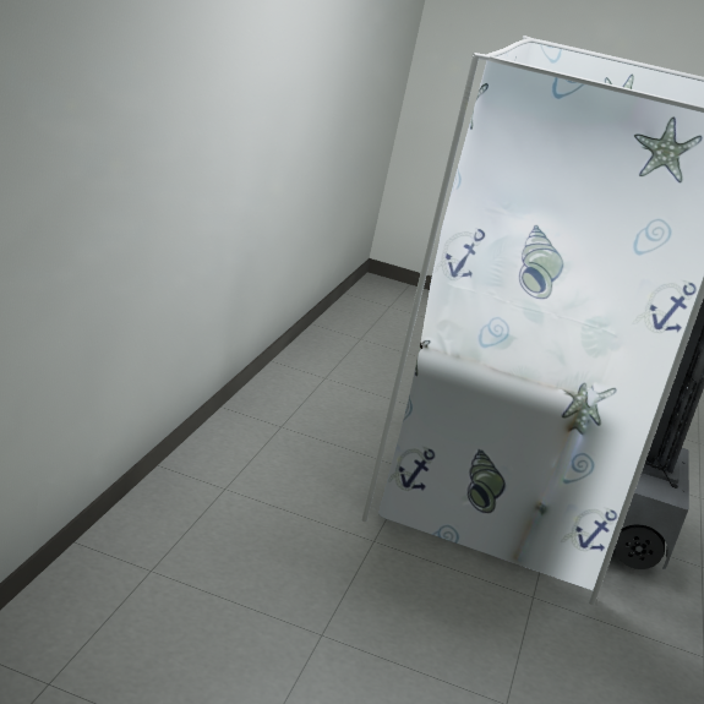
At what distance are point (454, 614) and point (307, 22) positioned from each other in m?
2.36

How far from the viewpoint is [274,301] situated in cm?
485.5

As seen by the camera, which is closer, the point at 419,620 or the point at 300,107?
the point at 419,620

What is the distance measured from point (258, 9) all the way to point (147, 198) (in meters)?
0.89

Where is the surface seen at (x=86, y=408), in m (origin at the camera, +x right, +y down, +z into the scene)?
(-0.836, 0.177, 3.241)

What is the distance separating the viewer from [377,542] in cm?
379.1

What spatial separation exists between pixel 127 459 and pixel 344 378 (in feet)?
5.11

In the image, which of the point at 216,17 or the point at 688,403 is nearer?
the point at 216,17

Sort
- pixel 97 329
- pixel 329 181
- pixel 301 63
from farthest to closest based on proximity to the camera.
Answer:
pixel 329 181
pixel 301 63
pixel 97 329

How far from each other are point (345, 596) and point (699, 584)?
4.746ft

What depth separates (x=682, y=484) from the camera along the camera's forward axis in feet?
13.07

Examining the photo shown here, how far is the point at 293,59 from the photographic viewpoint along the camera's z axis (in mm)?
4100

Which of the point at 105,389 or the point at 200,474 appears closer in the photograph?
the point at 105,389

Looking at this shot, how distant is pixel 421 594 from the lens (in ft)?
11.68

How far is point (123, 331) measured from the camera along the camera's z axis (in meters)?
3.33

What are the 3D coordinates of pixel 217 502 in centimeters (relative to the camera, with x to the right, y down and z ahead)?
(-49.8, 55.7, 382.1)

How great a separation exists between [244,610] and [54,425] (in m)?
0.84

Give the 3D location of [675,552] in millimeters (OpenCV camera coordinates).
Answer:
(1293, 803, 4154)

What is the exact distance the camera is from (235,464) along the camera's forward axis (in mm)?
4093

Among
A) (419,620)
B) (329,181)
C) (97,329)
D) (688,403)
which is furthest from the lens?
(329,181)

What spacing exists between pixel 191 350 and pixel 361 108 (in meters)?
1.94

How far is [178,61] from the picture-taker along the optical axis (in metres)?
3.13

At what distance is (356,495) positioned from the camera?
4066 mm
